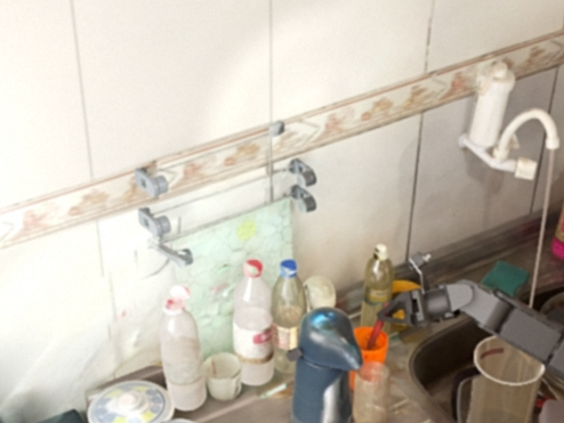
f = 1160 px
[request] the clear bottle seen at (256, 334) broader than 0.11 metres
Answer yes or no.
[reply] No
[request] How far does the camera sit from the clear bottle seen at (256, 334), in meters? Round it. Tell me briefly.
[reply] Somewhere near 2.2 metres.
